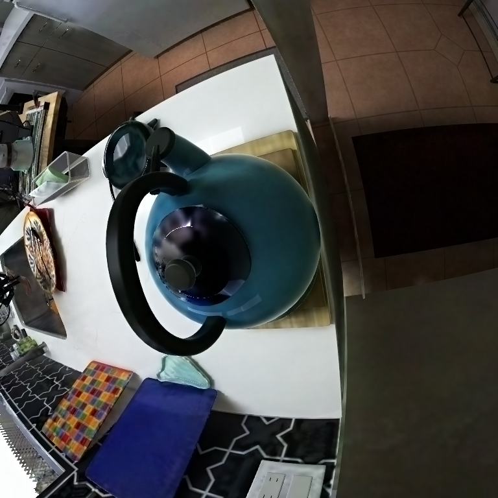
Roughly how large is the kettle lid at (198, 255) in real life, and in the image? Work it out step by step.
True size ≈ 9.3 cm
Edges: (162, 218), (235, 292)
Size in the image = √((235 − 162)² + (292 − 218)²) = 104 px
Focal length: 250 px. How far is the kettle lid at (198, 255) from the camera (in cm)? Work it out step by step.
Depth = focal length × true size ÷ size in the image = 250 × 9.3 ÷ 104 = 22.4 cm
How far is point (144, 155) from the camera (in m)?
0.370
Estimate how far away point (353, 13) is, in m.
0.844
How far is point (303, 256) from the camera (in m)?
0.227
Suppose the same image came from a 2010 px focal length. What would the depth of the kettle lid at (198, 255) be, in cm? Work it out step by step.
Depth = focal length × true size ÷ size in the image = 2010 × 9.3 ÷ 104 = 179.7 cm
